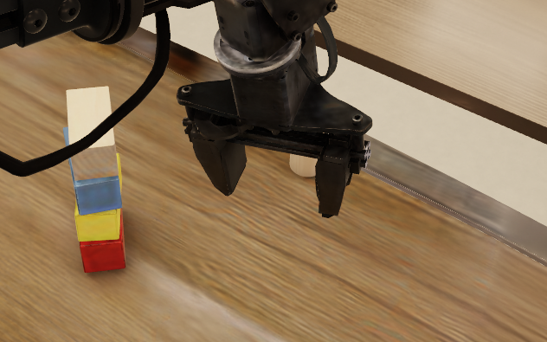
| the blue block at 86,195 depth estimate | 63.7 centimeters. |
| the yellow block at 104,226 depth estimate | 66.1 centimeters. |
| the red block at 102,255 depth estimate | 67.9 centimeters. |
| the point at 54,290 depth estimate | 67.9 centimeters. |
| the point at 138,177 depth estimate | 76.0 centimeters. |
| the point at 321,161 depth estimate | 46.8 centimeters. |
